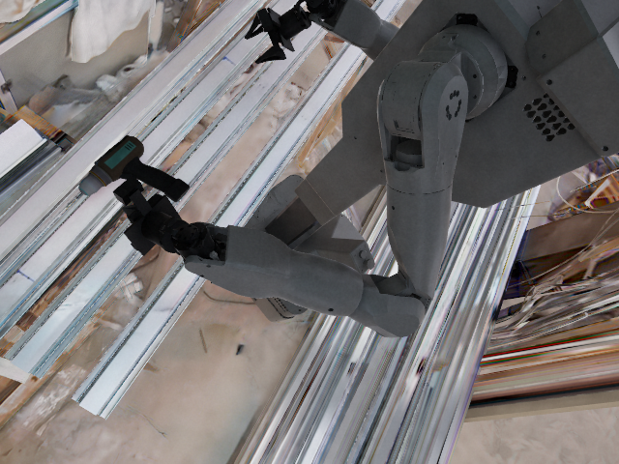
Range to the shiny metal profile at (324, 419)? A rough figure will do. Reply in plain English. Answer: The shiny metal profile at (324, 419) is at a depth of 6 feet.
Work out how far the long white profile at (28, 275) is from the camera's viewpoint. A rough figure will do. Reply in plain English. Answer: From the lens, the long white profile at (28, 275) is about 3 feet away.
Depth-wise, which is further back, the point at (257, 446) or the long straight profile at (147, 332)? Reply in plain English. Answer: In terms of distance to the camera, between the point at (257, 446) and the long straight profile at (147, 332) the larger belongs to the point at (257, 446).
Is the distance from the camera to the point at (451, 312) smaller than the distance from the camera to the point at (527, 128)? (Y/N) Answer: N
Where along the depth axis is the point at (35, 412), counting from the camera? A rough figure will do. Reply in plain English. Answer: The distance between the camera and the point at (35, 412) comes out to 5 feet.
Find the real distance, not the image one, between the long white profile at (28, 275) and the long straight profile at (147, 332). A rough figure will do. Reply in plain English. Answer: The real-world distance between the long white profile at (28, 275) and the long straight profile at (147, 332) is approximately 1 foot.
I want to know how far the point at (510, 238) is from the camera. A rough figure will do. Reply in plain English. Answer: The camera sees the point at (510, 238) at a depth of 7 feet.
